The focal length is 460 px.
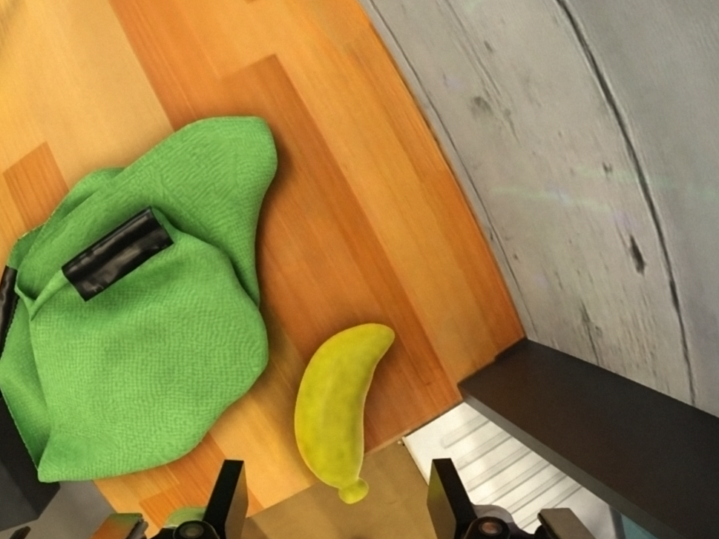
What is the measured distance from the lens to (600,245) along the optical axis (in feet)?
0.486

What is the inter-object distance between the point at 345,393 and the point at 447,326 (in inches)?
2.67

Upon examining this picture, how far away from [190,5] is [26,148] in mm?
109

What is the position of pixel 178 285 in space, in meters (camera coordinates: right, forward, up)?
(-0.078, 0.191, -0.007)

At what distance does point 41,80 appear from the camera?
0.181m

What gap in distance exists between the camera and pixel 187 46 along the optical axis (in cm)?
19.5

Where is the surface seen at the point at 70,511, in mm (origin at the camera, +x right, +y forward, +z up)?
(-588, 733, -501)

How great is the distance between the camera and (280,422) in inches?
8.65

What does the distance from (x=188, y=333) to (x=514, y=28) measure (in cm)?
17.2

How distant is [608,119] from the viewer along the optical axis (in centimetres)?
11.6

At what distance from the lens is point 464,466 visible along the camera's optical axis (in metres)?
0.243

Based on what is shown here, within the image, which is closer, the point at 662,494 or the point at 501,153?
the point at 662,494

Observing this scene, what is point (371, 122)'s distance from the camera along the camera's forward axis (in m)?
0.215

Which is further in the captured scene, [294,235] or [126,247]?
[294,235]

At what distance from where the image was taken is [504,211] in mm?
202

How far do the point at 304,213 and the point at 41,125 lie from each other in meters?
0.141

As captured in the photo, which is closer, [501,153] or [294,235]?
[501,153]
